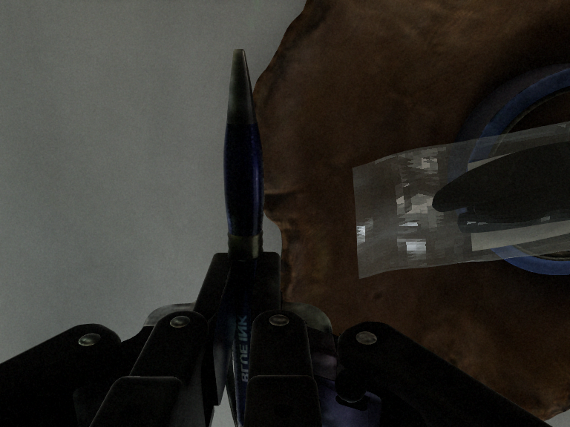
lateral delta fingertips to the wrapped cutlery packet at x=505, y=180
A) left by 10.0 cm
B) right by 10.0 cm
Answer:
B) right by 10.0 cm
Horizontal and vertical move so the jaws point at the blue tape roll at x=531, y=89?
A) left by 11.3 cm, then up by 5.4 cm
B) right by 11.3 cm, then up by 5.4 cm
C) left by 11.3 cm, then down by 5.4 cm
D) right by 11.3 cm, then down by 5.4 cm
Answer:
B) right by 11.3 cm, then up by 5.4 cm
depth of the blue tape roll at x=531, y=89
A) 18.6 cm
B) 33.3 cm
Answer:
A) 18.6 cm
How far must you still advance to be level with the wrapped cutlery packet?
A) 8.9 cm
B) 4.4 cm
C) 2.2 cm
Answer:
B) 4.4 cm
In the robot's wrist image, does the tool tip move up or down to aim at the wrapped cutlery packet?
A) up
B) down
Answer:
A) up
